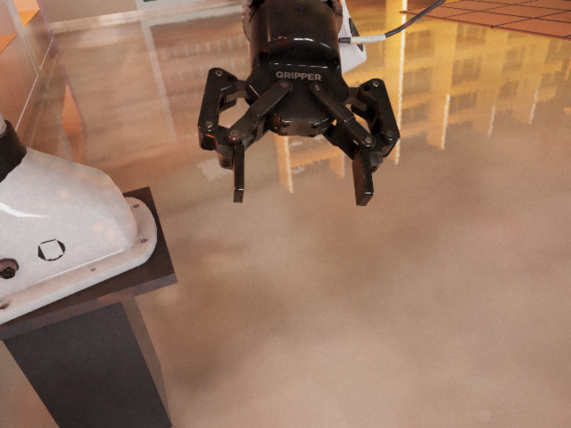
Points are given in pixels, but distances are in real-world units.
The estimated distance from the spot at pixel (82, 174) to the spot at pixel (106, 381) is 24.0 cm.
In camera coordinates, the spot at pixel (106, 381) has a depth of 49.6 cm.
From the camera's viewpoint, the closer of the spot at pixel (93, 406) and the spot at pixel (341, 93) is the spot at pixel (341, 93).
